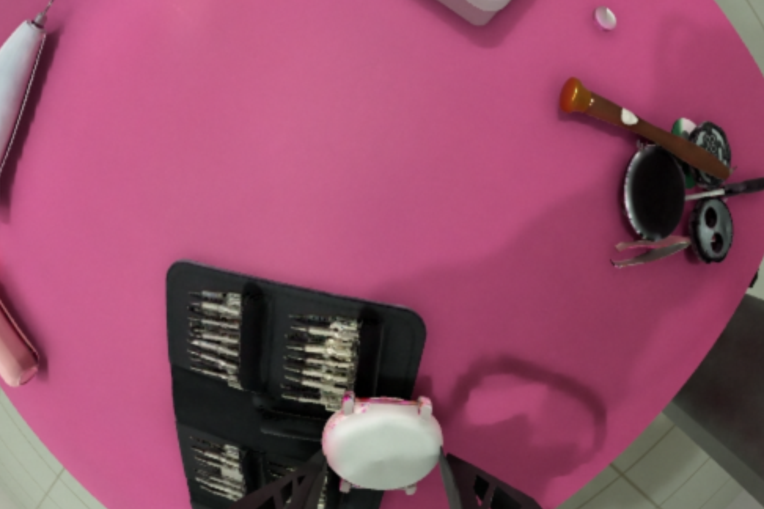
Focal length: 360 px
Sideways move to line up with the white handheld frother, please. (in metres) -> Left: 0.197 m.
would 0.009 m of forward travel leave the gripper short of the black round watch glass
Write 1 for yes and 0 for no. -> 1
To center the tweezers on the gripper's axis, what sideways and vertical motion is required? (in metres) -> Right: 0.130 m / up: 0.068 m.
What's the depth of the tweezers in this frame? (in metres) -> 0.118 m.
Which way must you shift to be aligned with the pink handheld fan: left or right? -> Left.
